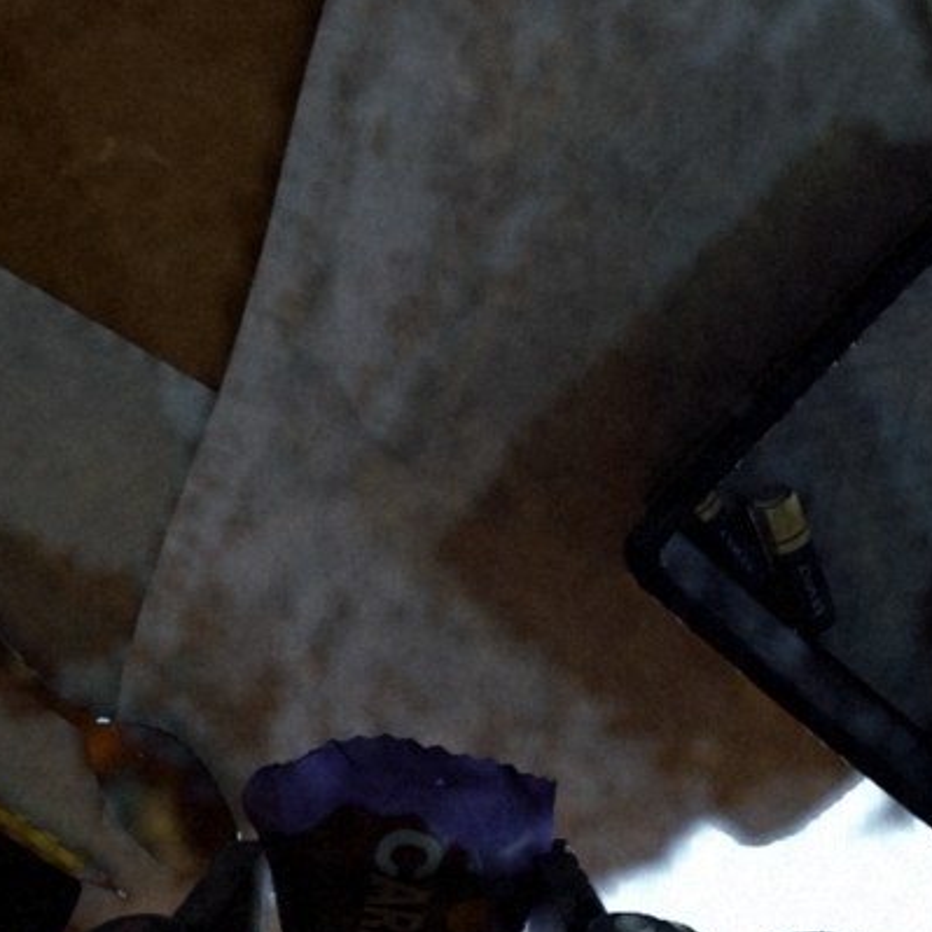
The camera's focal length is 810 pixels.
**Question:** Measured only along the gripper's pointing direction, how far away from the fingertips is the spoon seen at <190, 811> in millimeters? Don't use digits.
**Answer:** one hundred fifty-one millimetres

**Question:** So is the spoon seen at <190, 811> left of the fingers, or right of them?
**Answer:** left

